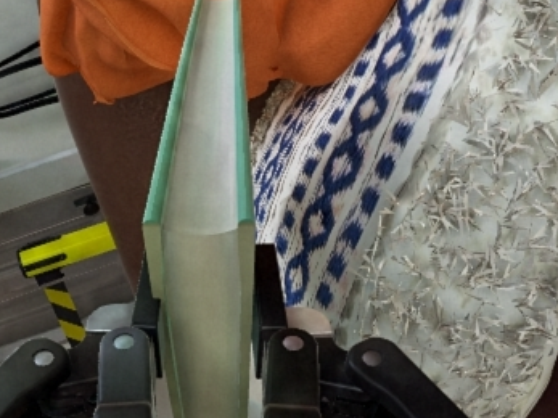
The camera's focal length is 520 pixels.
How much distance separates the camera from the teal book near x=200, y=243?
125 mm
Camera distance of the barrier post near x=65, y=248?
1010 mm
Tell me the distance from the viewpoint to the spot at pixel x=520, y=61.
238 mm
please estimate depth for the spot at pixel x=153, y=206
120 mm
